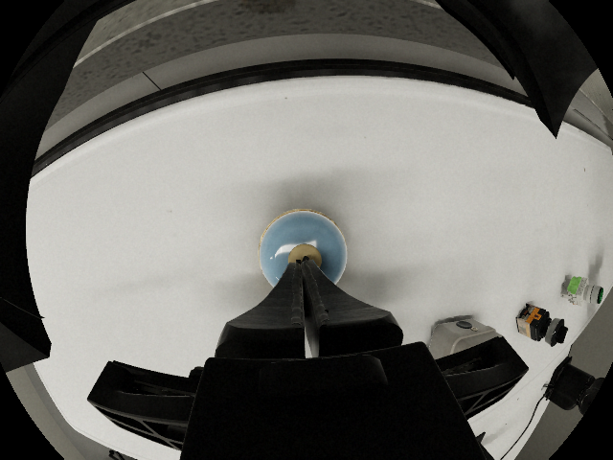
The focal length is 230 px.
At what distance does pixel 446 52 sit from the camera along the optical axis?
132mm

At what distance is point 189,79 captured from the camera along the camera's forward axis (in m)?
0.14

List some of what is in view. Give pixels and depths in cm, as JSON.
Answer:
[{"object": "black rotary knob switch", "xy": [538, 329], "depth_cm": 14.3}]

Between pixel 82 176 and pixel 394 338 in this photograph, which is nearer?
pixel 394 338

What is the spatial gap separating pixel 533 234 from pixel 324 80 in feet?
0.96

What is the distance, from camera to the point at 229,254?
16.3cm

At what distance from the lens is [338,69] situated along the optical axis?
17.2cm

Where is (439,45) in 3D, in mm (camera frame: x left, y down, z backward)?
(-92, -128, -104)

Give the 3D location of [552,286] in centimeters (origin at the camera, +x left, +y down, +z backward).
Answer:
(-35.8, 8.2, -18.9)

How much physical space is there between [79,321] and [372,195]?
1.093 ft

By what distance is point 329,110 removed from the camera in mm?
163

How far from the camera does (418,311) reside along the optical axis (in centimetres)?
17.3

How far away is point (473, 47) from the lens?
0.10 metres

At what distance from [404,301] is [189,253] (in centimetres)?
17.7

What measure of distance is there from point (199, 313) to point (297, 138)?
157mm

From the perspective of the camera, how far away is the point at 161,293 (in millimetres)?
160

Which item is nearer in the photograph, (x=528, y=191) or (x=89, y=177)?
(x=89, y=177)

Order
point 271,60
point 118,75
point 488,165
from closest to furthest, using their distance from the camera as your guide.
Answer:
point 118,75
point 271,60
point 488,165
